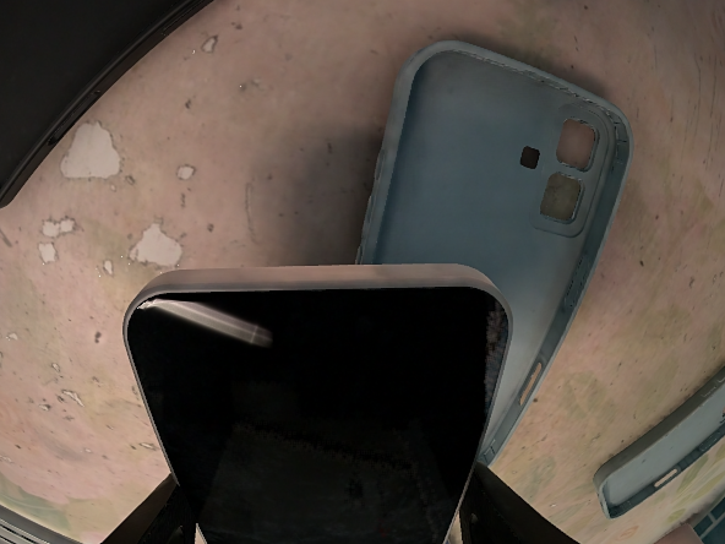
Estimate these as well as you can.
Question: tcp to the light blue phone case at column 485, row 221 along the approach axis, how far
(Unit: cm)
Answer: 4.3

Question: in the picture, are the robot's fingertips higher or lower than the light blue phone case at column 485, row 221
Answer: lower

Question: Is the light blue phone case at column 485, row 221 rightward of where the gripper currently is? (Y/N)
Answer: Y

